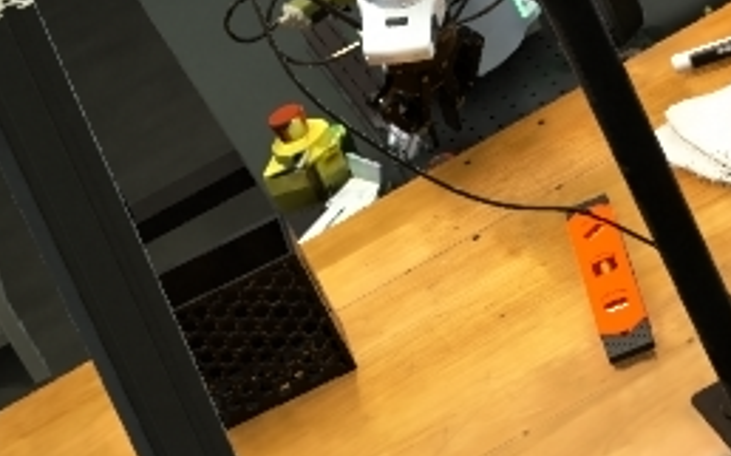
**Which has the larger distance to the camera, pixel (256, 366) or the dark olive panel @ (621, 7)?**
Looks like the dark olive panel @ (621, 7).

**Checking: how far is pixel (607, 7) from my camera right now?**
Roughly 2.70 metres.

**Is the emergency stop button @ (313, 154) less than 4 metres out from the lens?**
Yep

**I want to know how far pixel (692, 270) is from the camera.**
Pixel (692, 270) sits about 1.87 metres away.

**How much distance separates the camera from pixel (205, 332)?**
That's 2.17 metres.

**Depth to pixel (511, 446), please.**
Approximately 2.04 metres.

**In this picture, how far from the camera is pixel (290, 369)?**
Depth: 2.24 metres.

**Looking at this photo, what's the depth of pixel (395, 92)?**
The depth is 2.43 metres.

